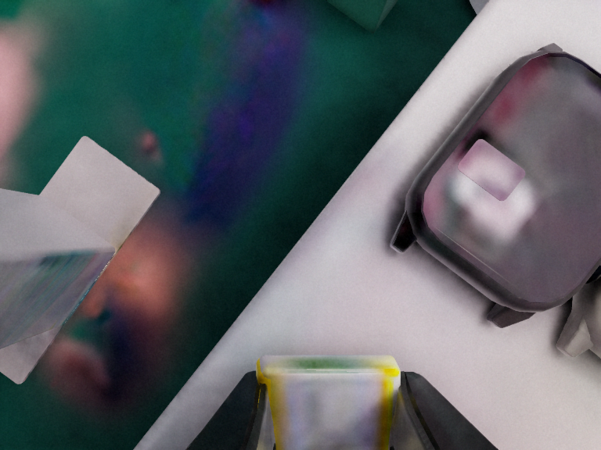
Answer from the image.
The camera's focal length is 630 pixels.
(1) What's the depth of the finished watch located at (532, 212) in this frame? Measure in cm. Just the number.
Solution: 11
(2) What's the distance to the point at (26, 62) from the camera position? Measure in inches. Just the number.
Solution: 11
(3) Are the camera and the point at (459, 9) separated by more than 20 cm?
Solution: yes
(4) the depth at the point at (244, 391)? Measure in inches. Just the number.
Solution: 4
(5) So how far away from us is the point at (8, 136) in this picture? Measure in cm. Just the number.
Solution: 28
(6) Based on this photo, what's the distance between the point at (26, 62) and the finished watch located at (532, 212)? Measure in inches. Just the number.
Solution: 9
